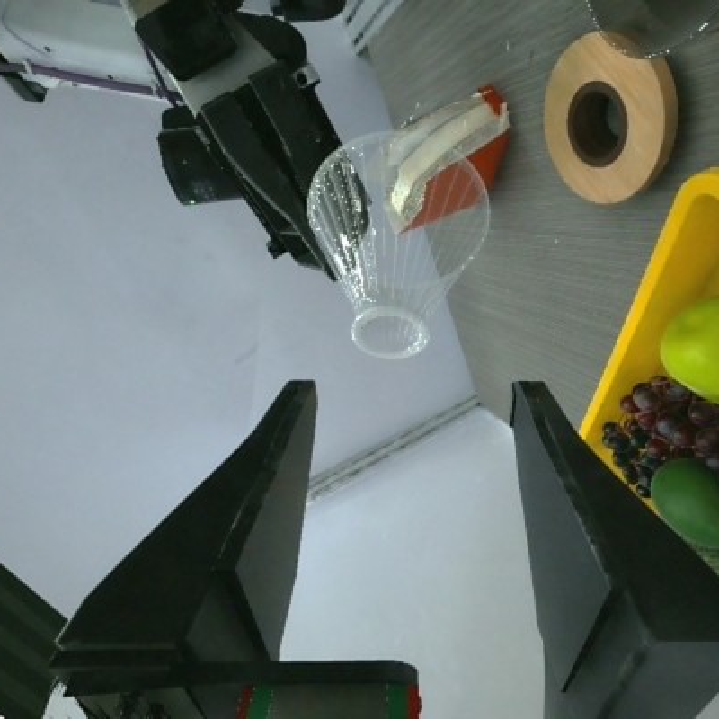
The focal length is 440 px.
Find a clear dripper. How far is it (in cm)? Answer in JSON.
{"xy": [410, 236], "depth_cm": 18.8}
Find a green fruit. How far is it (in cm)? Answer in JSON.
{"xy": [698, 335], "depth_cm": 29.7}
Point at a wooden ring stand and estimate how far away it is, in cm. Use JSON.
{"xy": [572, 85], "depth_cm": 33.8}
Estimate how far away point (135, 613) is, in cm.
7.6
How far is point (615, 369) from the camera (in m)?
0.390
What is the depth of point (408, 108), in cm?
65.4
